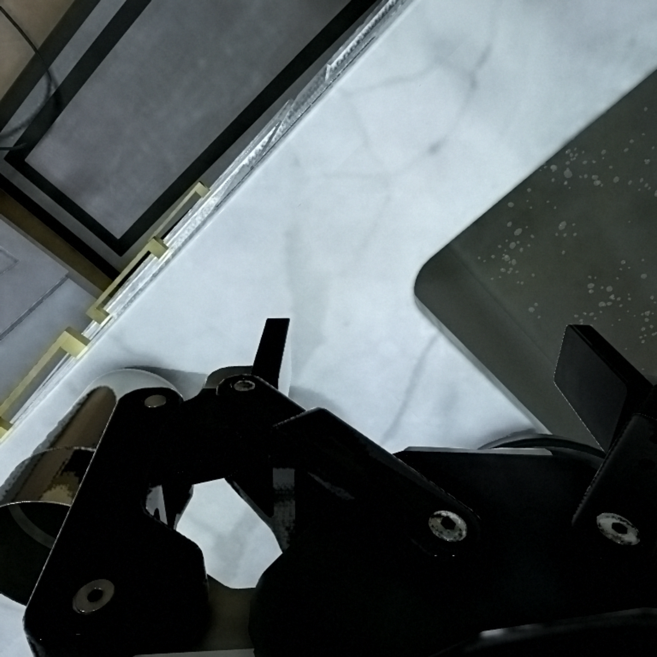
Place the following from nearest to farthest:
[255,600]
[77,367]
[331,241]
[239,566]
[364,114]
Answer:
1. [255,600]
2. [364,114]
3. [331,241]
4. [77,367]
5. [239,566]

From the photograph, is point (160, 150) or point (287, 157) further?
point (160, 150)

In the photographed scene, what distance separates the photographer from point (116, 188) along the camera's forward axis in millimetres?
1141

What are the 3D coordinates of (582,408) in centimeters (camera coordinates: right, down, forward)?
(7.3, 2.3, 14.9)

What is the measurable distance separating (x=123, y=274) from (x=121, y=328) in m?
0.427

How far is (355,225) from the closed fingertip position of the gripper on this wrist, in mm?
78

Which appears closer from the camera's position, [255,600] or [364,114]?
[255,600]

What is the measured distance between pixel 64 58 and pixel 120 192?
0.887 ft

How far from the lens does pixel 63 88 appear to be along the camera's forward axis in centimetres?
104.2

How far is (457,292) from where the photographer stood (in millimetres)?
373

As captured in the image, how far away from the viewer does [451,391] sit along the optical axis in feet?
0.918

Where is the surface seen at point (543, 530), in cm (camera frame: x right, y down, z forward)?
(3.5, 3.3, 8.4)

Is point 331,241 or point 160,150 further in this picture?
point 160,150

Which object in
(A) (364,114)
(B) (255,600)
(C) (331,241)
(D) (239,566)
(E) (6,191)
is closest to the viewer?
(B) (255,600)

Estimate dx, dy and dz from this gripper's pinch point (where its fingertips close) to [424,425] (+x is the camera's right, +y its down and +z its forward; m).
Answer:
(0.024, 0.054, 0.116)

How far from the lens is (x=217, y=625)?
75mm

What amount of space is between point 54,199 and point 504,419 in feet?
3.839

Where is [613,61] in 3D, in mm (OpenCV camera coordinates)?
(111, -104, 201)

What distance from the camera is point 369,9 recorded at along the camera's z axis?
0.972 meters

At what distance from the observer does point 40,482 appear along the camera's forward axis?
19.1 cm

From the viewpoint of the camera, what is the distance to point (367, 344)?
26.5cm

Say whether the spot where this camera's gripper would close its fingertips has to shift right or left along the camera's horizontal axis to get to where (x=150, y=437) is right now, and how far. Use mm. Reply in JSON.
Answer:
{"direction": "left", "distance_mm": 65}

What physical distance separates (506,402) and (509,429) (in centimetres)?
1.9

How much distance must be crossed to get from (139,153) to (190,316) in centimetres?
98.1

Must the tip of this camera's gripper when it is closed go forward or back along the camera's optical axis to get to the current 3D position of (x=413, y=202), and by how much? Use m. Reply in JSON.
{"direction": "forward", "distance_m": 0.053}

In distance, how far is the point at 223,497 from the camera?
321mm

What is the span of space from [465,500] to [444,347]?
0.180 metres
